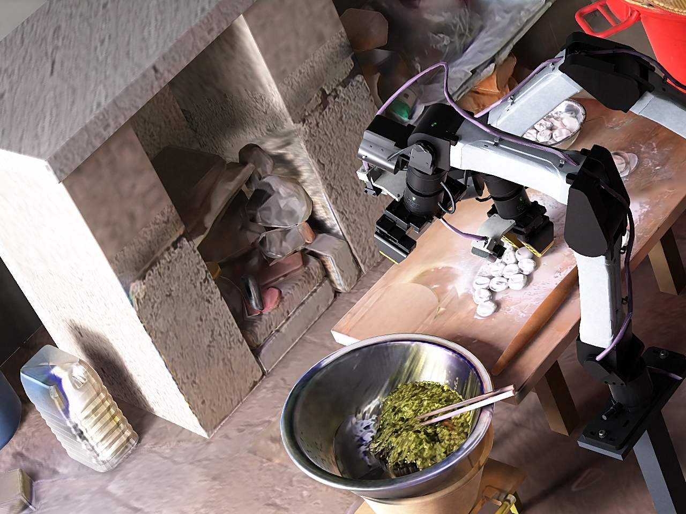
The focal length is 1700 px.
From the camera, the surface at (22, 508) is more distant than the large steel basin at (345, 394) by 0.53 metres.
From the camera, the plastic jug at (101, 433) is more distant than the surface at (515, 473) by 0.51 metres.
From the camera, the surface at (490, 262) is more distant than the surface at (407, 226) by 0.40 metres.
